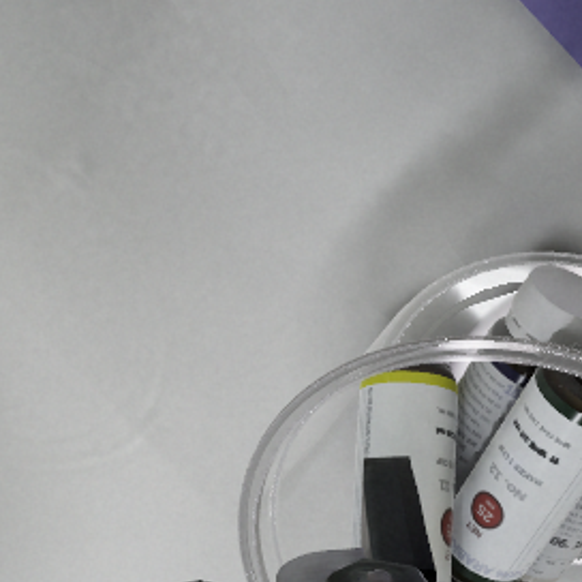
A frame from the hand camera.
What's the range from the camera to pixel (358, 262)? 29.3 centimetres
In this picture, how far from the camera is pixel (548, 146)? 26.4 centimetres
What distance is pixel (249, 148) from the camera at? 29.0 centimetres
